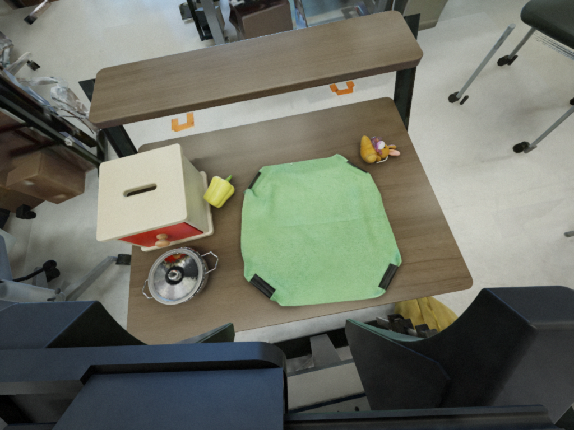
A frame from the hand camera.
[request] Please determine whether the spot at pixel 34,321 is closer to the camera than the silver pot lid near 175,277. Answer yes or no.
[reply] Yes.
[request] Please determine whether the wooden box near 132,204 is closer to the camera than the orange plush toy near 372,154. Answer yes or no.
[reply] Yes.
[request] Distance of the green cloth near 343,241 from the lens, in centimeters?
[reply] 43.0 cm.
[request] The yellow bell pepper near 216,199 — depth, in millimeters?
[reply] 444 mm.
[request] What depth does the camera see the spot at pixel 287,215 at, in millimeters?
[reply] 455 mm.
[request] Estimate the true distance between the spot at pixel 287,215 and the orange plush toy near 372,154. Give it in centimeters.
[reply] 21.7 cm.
